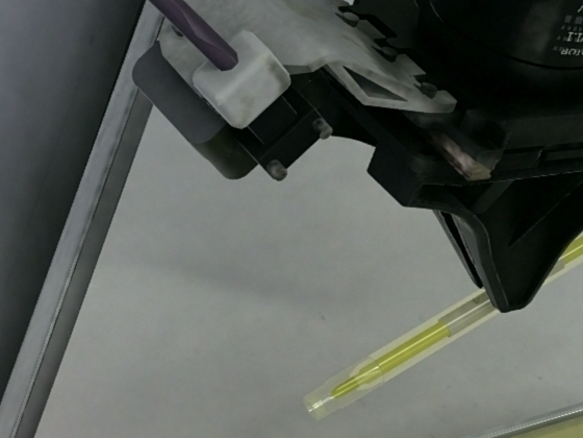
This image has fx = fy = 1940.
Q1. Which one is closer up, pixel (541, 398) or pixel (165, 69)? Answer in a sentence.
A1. Pretty sure it's pixel (165, 69).

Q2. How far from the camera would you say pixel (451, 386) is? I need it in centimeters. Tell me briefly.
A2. Depth: 77.6 centimeters.

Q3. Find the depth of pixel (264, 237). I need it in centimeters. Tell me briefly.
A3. Close to 81.2 centimeters.

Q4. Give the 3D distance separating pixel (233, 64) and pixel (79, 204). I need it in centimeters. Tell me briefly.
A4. Approximately 34.4 centimeters.

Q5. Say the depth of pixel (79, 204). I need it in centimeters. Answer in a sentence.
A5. The camera is 84.3 centimeters from pixel (79, 204).

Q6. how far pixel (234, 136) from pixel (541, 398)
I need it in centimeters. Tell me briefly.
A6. Approximately 27.4 centimeters.

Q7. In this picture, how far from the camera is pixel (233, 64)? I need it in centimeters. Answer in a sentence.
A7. I'd estimate 50.9 centimeters.

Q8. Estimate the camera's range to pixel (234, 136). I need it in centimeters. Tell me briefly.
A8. Estimated at 53.9 centimeters.

